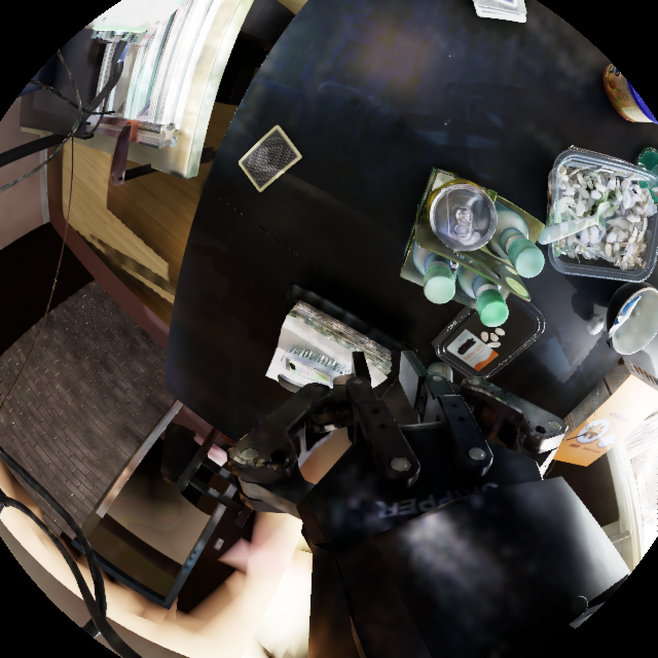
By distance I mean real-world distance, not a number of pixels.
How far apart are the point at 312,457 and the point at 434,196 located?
865mm

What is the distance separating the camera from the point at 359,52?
0.649ft

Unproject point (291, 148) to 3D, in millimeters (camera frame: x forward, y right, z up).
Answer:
(302, -51, 243)

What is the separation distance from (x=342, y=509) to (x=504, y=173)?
0.361 m

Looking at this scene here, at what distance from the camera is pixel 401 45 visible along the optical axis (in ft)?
0.584

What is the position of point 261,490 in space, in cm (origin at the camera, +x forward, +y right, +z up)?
(7.4, -2.2, -5.3)

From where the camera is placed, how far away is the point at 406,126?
246 millimetres

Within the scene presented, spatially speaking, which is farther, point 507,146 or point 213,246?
point 213,246

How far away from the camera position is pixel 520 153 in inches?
8.38

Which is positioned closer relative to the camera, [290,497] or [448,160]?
[290,497]

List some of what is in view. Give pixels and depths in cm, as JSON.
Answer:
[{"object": "yellow can", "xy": [472, 228], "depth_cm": 17.4}, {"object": "scrub brush", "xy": [301, 369], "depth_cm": 39.4}]

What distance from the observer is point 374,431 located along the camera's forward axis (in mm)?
83

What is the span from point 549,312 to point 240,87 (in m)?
1.152

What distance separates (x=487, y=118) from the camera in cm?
20.4

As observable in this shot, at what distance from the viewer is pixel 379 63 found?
0.661 feet

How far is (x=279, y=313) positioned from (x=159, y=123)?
0.383m

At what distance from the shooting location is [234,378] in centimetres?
68.9
